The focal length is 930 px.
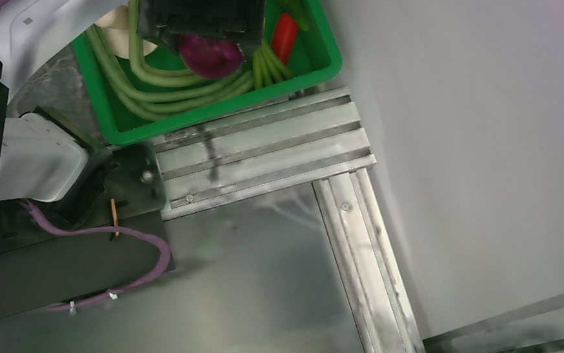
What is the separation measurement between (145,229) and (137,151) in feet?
0.260

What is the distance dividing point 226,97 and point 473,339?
33.7 cm

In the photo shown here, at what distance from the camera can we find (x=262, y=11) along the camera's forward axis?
0.825 metres

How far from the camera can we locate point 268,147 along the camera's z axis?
97.1cm

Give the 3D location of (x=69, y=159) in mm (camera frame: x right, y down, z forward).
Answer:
(-172, -14, 751)

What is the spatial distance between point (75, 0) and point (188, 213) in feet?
1.317

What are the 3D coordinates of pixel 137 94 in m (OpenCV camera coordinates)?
(-0.144, -0.082, 0.928)

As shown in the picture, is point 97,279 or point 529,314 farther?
point 97,279

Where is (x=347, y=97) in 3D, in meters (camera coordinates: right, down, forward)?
(0.070, -0.084, 0.992)

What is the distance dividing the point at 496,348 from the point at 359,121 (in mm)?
290

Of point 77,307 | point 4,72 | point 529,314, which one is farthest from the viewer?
point 77,307

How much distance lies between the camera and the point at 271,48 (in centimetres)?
96.3

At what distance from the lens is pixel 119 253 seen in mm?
915

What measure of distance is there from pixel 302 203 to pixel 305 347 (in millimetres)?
144

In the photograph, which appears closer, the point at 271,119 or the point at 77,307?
the point at 77,307

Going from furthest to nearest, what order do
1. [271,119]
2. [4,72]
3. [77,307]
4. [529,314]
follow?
[271,119]
[77,307]
[529,314]
[4,72]

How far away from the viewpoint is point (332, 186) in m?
0.958

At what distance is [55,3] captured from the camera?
0.553 meters

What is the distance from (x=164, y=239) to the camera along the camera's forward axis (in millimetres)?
922

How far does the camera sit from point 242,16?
0.810 meters

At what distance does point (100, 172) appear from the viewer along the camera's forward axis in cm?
81.2

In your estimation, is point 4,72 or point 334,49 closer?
point 4,72

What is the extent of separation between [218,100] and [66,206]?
209 millimetres
